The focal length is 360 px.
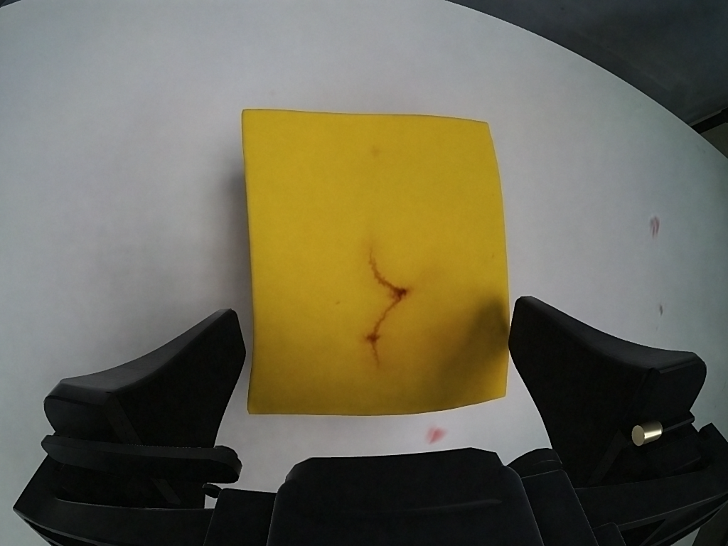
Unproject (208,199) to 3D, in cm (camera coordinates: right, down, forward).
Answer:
(-8.3, -3.9, 17.6)

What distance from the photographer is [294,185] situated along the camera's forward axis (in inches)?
4.82

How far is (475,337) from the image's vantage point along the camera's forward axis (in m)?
0.131

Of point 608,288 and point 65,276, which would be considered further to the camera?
point 608,288

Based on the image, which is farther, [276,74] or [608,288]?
[608,288]

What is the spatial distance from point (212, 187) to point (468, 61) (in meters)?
0.184

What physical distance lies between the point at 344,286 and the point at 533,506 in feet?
0.328

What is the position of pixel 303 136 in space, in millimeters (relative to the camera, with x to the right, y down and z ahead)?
(-22, -50, 124)

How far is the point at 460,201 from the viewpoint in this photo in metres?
0.132

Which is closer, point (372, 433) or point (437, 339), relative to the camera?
point (437, 339)

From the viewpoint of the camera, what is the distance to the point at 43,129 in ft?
0.515

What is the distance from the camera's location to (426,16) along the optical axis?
204mm

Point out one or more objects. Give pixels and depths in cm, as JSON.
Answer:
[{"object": "yellow sponge", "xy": [391, 259], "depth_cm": 12.7}]

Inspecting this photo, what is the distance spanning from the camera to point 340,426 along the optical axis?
18.0 cm

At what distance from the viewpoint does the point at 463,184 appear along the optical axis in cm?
13.3

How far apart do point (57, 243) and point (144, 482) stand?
178 mm

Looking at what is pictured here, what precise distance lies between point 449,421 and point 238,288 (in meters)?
0.139

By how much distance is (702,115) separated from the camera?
50.1 centimetres
